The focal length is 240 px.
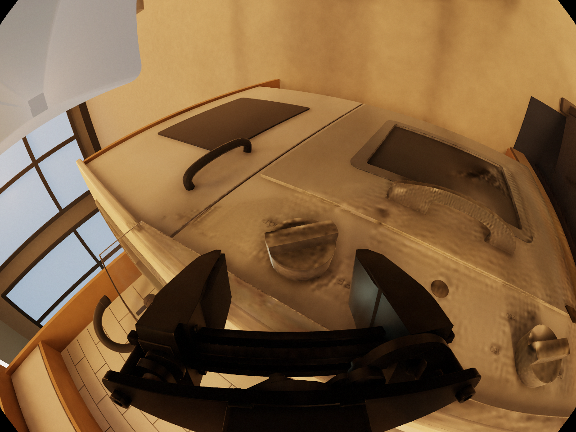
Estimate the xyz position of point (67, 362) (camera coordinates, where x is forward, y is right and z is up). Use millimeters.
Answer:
(265, -445, -294)

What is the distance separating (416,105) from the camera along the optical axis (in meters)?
0.427

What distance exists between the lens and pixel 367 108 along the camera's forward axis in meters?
0.379

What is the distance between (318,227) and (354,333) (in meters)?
0.082

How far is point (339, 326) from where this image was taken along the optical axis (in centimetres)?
11.4

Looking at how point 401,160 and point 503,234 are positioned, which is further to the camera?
point 401,160

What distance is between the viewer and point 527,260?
12.9 cm

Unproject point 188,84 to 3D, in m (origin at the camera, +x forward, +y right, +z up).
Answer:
(0.789, -0.395, 0.520)

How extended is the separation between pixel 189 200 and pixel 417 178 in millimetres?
220

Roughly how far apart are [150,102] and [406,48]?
1.206 meters

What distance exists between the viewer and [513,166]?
0.834ft

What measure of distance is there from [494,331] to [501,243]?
0.256 feet

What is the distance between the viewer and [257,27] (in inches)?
19.91

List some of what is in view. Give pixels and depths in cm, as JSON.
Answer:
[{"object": "oven knob", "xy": [290, 247], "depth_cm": 13.3}, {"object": "oven door", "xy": [443, 195], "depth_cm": 15.4}]

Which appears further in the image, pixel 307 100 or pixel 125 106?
pixel 125 106

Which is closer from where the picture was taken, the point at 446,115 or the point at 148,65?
the point at 446,115

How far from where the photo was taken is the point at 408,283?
0.220 ft

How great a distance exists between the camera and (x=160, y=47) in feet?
2.429
